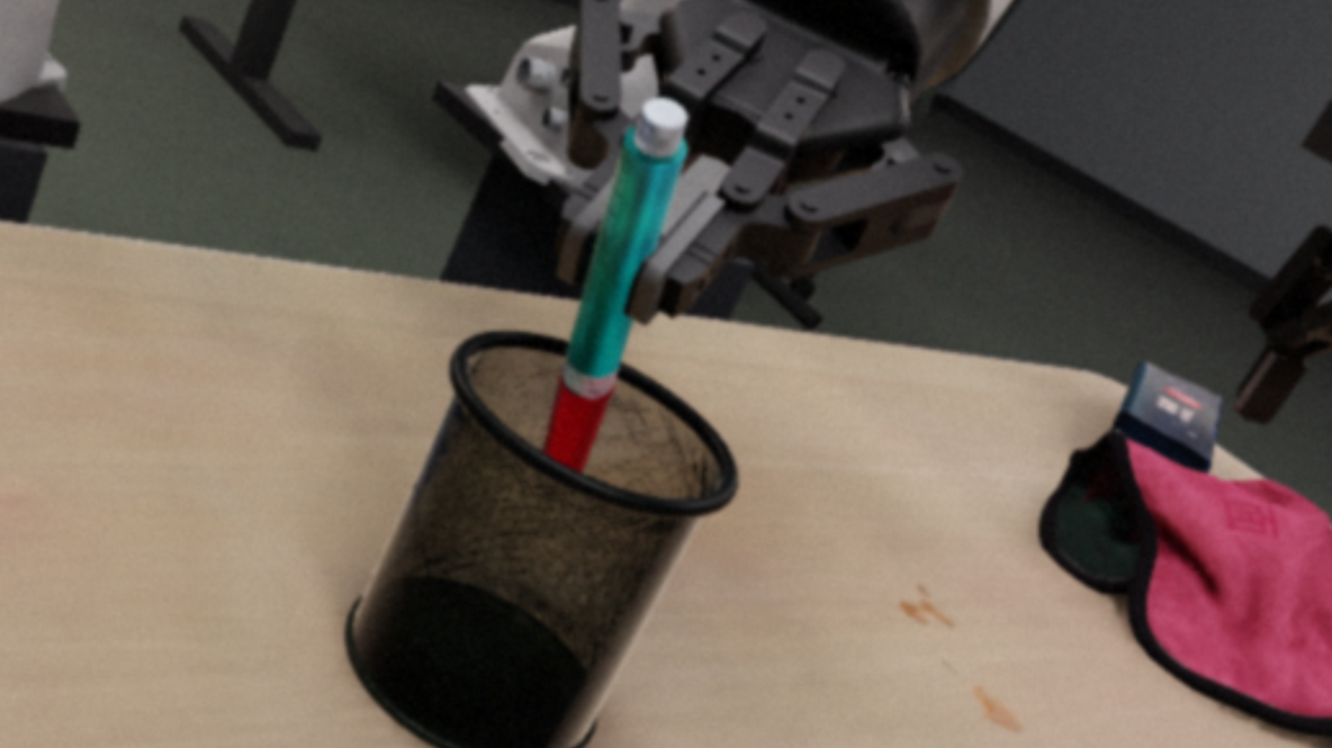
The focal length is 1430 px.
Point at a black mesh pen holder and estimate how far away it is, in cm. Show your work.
Position in the image: (505, 659)
Opposite edges: (404, 506), (655, 606)
Span in pixels = sqrt((655 - 404)^2 + (606 - 506)^2) = 270 px
Actual span ≈ 7.7 cm
Distance from the camera = focal length * actual span / span in pixels = 1430 * 7.7 / 270 = 40.8 cm
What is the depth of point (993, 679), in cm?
57.7
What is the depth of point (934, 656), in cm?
57.5
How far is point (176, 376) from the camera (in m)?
0.537
